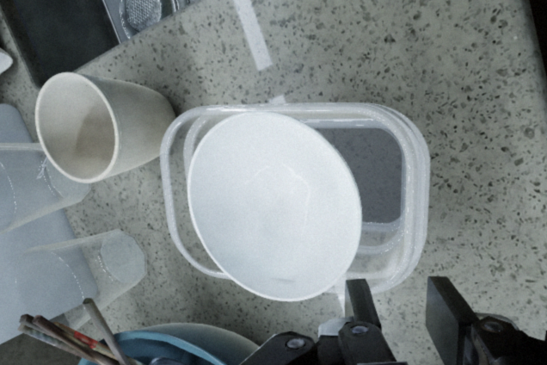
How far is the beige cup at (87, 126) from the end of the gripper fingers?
approximately 0.382 meters

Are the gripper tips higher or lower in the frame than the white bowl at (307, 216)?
lower

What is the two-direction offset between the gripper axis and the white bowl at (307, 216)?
left: 0.033 meters, down: 0.014 meters

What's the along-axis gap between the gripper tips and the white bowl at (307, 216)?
approximately 0.181 meters

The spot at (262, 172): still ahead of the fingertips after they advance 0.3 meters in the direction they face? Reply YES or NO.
NO

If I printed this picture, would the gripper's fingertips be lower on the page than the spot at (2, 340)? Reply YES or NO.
NO

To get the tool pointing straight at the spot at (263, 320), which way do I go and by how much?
left: 0.081 meters, down: 0.156 meters

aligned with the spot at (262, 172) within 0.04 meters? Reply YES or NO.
NO

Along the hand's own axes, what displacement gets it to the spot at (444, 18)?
right: 0.073 meters, up: 0.133 meters, forward: 0.213 meters

